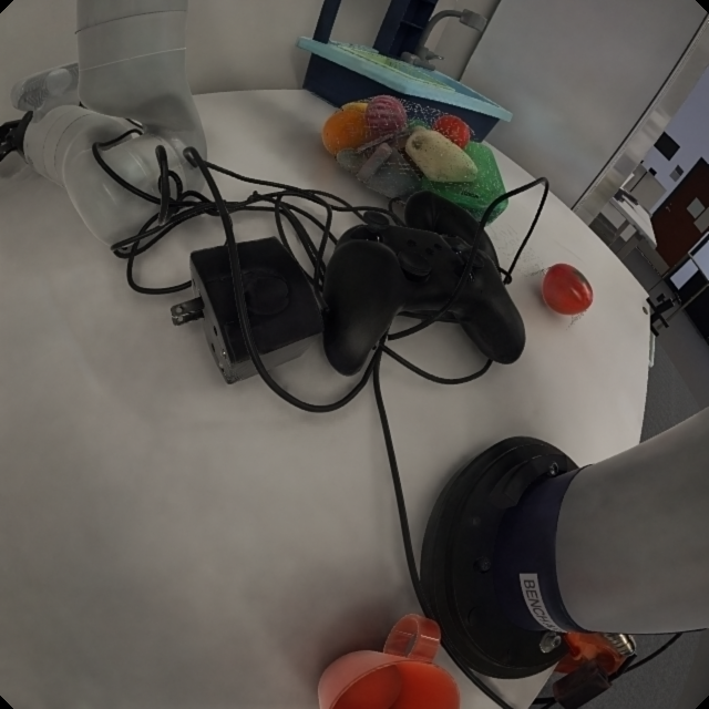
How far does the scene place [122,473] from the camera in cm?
13.1

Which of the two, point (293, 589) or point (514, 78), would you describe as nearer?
point (293, 589)

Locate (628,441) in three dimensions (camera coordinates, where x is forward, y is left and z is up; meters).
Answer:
(0.266, -0.287, -0.091)

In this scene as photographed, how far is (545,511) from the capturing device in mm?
132

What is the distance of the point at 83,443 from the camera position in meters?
0.13

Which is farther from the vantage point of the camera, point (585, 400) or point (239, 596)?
point (585, 400)

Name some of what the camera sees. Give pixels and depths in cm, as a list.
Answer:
- red toy tomato (563, 283): 29.3 cm
- tangled black cable (322, 409): 16.7 cm

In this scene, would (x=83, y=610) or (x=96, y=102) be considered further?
(x=96, y=102)

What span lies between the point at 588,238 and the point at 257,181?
0.66m

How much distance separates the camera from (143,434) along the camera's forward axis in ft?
0.48

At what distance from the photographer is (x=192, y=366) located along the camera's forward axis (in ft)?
0.57

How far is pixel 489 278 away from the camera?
21.8 cm

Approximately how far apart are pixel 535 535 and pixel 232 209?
275 mm

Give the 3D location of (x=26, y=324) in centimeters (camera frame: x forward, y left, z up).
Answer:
(14.4, 21.1, 2.0)

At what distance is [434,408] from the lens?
21.1 centimetres

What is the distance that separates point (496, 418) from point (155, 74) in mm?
311

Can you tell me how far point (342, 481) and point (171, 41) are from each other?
10.51 inches

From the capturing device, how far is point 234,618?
0.11m
